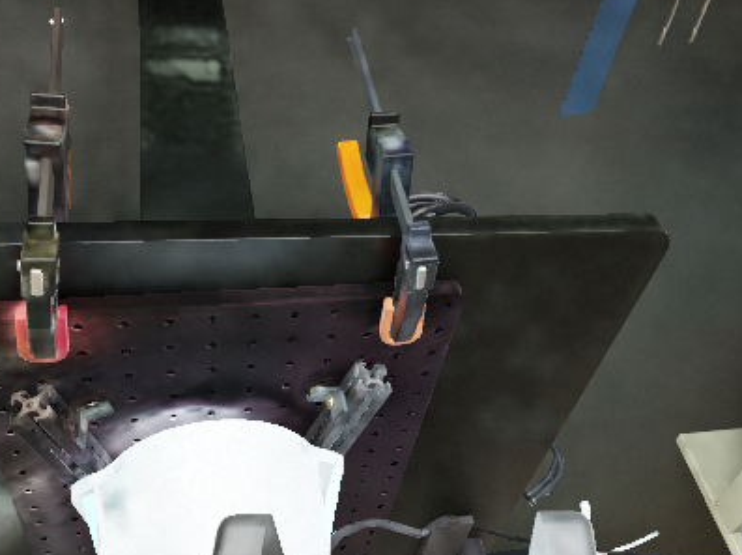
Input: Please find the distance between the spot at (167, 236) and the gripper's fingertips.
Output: Looks like 14.1 inches.
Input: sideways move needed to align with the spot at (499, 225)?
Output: Around 2.1 inches to the right.
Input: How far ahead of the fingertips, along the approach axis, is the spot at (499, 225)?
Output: 13.3 inches.
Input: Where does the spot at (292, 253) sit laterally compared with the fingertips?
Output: My estimate is 3.0 inches to the left.
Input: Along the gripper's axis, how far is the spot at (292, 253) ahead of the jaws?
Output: I'd say 11.7 inches.
